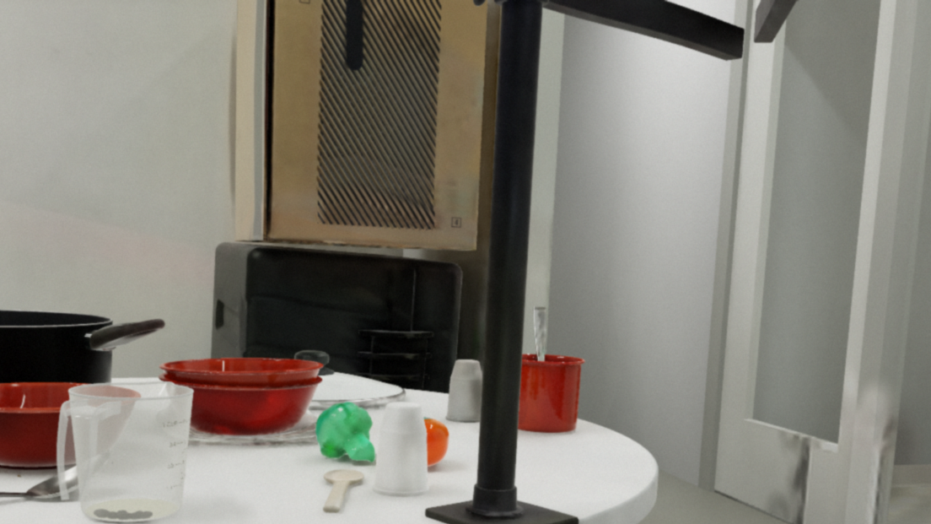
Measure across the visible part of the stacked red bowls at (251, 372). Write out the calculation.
Real span: about 14.9 cm
Opposite edges: (163, 372), (318, 372)
Apparent span = 318 - 163 = 155 px
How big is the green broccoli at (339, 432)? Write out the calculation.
Real span: about 4.9 cm
Opposite edges: (315, 432), (369, 432)
Apparent span = 369 - 315 = 54 px
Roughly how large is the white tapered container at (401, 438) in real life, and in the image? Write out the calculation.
Real span: about 7.5 cm
Opposite edges: (400, 401), (400, 496)
Apparent span = 496 - 401 = 95 px
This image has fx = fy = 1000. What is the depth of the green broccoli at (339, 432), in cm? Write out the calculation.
Distance from the camera = focal length * real span / apparent span = 1000 * 4.9 / 54 = 90.7 cm
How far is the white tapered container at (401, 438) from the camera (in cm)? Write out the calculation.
Distance from the camera = focal length * real span / apparent span = 1000 * 7.5 / 95 = 78.9 cm
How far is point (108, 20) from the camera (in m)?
2.06
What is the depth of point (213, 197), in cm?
217.8
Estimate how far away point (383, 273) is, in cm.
163.1
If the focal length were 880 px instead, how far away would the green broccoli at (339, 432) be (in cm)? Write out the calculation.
Distance from the camera = focal length * real span / apparent span = 880 * 4.9 / 54 = 79.9 cm
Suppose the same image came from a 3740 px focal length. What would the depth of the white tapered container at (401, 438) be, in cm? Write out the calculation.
Distance from the camera = focal length * real span / apparent span = 3740 * 7.5 / 95 = 295.3 cm
